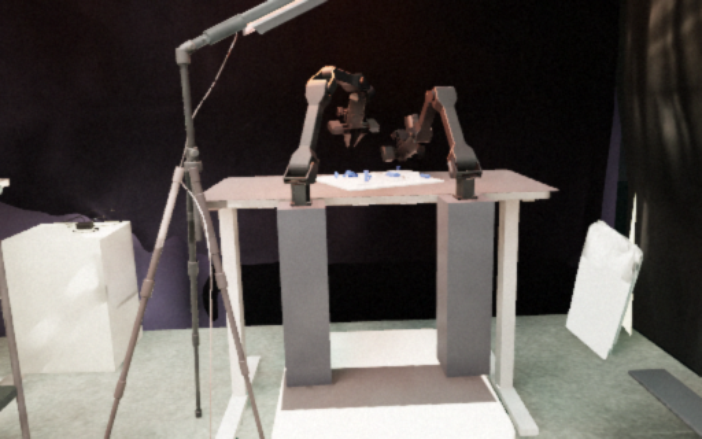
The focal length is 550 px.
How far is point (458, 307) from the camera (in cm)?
168.8
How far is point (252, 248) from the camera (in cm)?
286.1
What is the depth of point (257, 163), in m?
2.73
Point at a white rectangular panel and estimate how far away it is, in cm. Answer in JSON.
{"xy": [599, 320], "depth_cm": 253.3}
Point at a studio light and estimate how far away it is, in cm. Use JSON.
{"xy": [279, 14], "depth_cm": 169.8}
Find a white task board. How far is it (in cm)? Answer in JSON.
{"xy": [412, 180], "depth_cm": 205.9}
